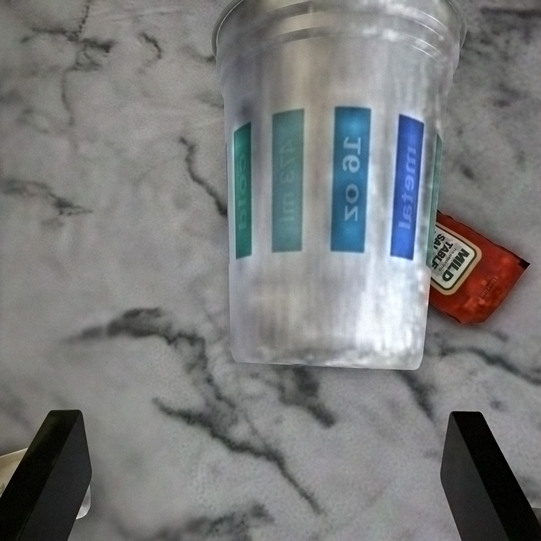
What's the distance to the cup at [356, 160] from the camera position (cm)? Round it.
Around 18 cm.
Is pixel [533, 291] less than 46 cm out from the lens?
Yes.
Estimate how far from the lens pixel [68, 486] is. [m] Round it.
Around 0.12 m.
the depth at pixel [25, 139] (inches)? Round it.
Around 10 in.
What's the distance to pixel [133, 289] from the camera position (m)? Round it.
Around 0.25 m.
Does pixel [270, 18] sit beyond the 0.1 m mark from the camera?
Yes.
